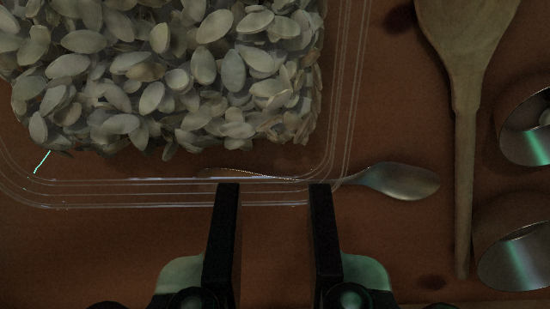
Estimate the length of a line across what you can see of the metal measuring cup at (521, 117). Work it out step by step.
Real span ≈ 5.6 cm
Endpoints: (521, 77), (521, 166)
Span in the image = 166 - 77 = 89 px
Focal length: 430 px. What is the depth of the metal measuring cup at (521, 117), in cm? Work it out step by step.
Distance = focal length · real span / span in the image = 430 · 5.6 / 89 = 27.1 cm
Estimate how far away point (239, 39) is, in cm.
20.0
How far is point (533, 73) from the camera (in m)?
0.26
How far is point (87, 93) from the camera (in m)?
0.21
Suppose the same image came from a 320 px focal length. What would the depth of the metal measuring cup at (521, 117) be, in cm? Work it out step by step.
Distance = focal length · real span / span in the image = 320 · 5.6 / 89 = 20.1 cm
